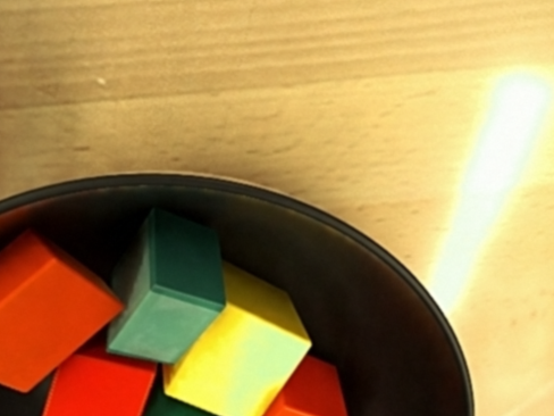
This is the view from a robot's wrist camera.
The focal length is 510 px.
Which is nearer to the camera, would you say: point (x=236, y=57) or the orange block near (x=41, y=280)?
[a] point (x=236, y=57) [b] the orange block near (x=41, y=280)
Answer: [b] the orange block near (x=41, y=280)
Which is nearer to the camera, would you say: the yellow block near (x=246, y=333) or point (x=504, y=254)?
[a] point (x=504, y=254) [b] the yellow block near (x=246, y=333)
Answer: [b] the yellow block near (x=246, y=333)
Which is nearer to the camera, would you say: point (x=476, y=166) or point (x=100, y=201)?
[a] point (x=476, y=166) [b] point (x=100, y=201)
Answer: [b] point (x=100, y=201)
